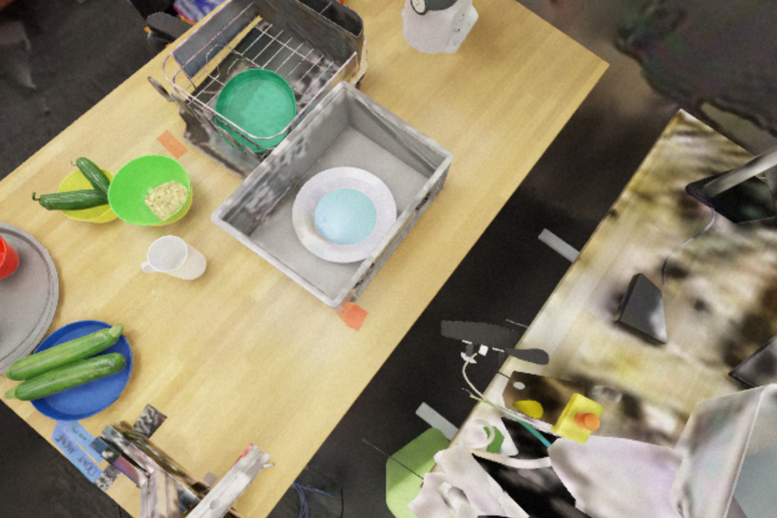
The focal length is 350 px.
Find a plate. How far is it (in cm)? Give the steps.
Position in the image: (330, 199)
Edges: (311, 251), (372, 174)
Size in pixels = √((372 - 311)² + (251 - 174)²) = 98 px
True size ≈ 22.6 cm
Distance from the camera = focal length · true size / size in pixels = 350 · 22.6 / 98 = 80.7 cm
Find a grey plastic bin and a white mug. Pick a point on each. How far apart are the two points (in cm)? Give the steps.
Grey plastic bin: at (307, 152), depth ≈ 76.2 cm
White mug: at (160, 257), depth ≈ 69.1 cm
Offset across the image ≈ 36.0 cm
Depth offset = 76.2 - 69.1 = 7.1 cm
Distance = √(offset across the image² + depth offset²) = √(36.0² + 7.1²) = 36.7 cm
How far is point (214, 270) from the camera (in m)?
0.746
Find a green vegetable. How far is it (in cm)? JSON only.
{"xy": [96, 368], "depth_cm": 64.2}
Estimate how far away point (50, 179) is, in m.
0.767
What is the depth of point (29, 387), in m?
0.619
